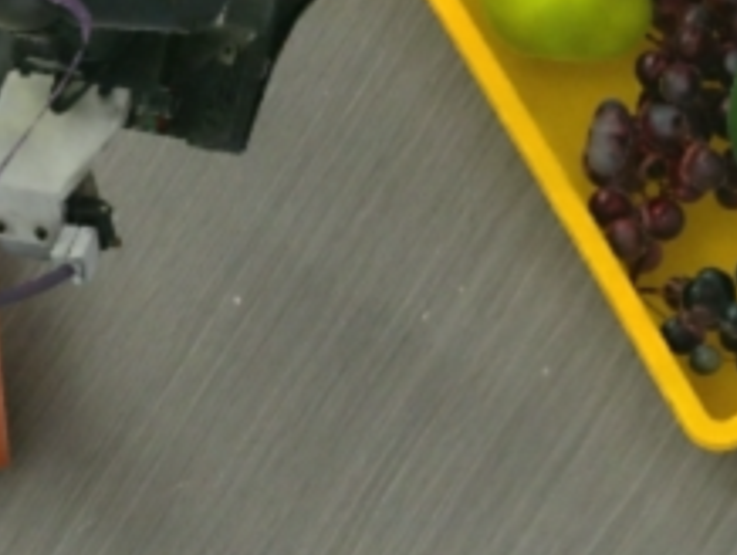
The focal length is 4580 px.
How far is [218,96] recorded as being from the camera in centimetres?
188.6

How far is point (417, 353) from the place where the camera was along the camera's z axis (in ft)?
7.276

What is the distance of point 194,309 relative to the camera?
2229 millimetres

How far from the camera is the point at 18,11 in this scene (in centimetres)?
181.6

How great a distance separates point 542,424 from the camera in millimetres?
2205

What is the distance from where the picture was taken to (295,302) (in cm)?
222.8

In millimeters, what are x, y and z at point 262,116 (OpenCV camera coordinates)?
(-52, -79, 2255)

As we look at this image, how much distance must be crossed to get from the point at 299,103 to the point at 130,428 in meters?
0.183

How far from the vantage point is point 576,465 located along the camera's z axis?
2199 millimetres

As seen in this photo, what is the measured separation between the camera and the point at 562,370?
2212 mm

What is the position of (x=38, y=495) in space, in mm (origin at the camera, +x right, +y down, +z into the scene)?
(-159, 105, 2206)

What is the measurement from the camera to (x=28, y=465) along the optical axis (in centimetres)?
221.1

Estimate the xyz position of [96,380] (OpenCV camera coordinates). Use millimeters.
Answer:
(-132, 50, 2221)

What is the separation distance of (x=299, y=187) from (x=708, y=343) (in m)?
0.214
